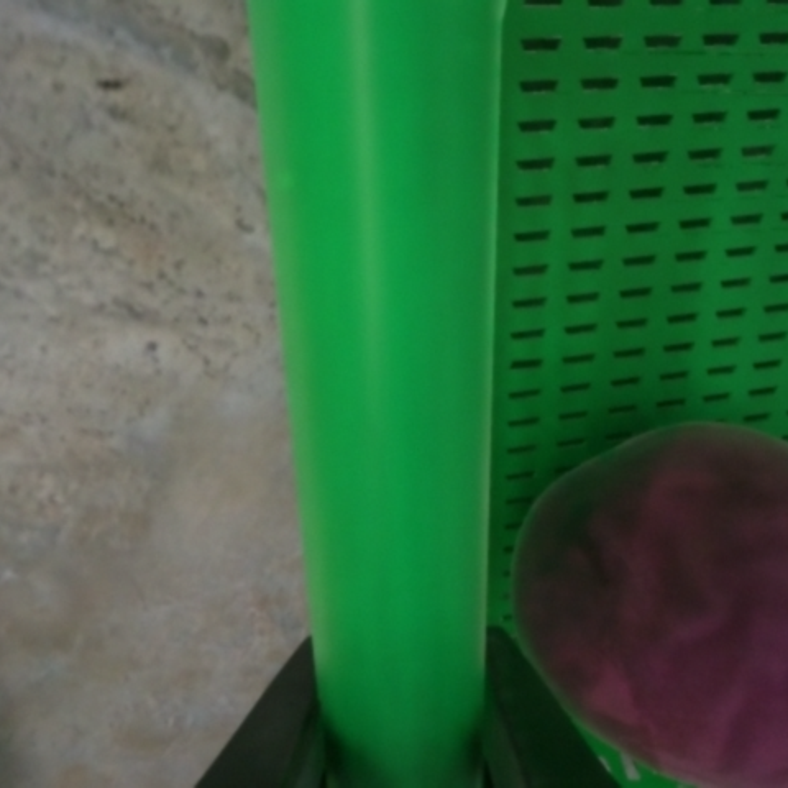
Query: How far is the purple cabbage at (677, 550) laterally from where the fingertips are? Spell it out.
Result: right by forty-four millimetres
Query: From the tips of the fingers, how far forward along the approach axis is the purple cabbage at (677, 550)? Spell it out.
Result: thirty millimetres
